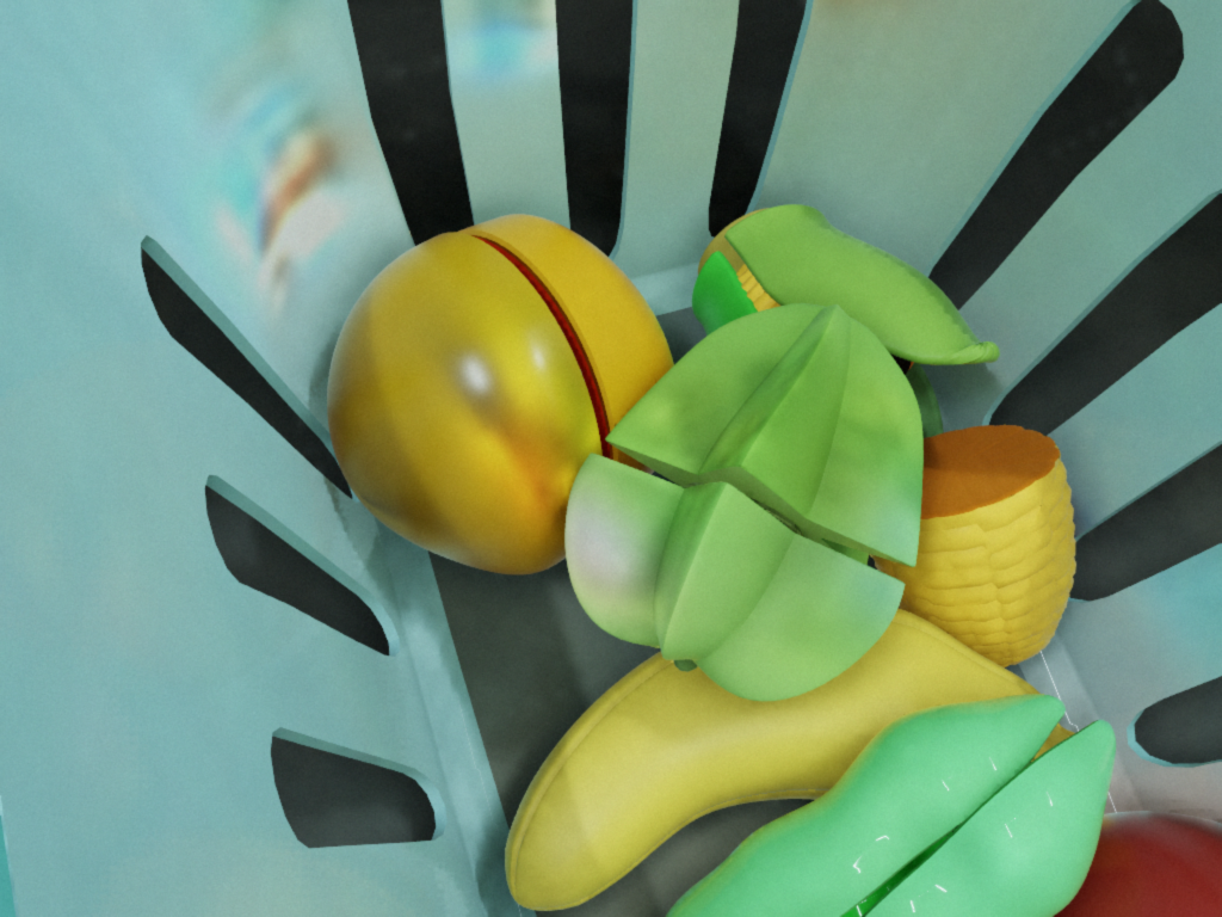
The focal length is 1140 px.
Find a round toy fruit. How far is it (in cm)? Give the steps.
Position in the image: (425, 365)
Edge pixels: (408, 540), (531, 274)
Size in the image = √((531 − 408)² + (540 − 274)²) = 293 px
Actual size ≈ 4.8 cm
Distance from the camera = focal length × actual size ÷ size in the image = 1140 × 4.8 ÷ 293 = 18.7 cm
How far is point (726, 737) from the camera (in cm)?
18.1
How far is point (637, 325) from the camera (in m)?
0.181
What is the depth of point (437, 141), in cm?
25.7
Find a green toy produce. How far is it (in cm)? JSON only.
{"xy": [833, 426], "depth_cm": 17.0}
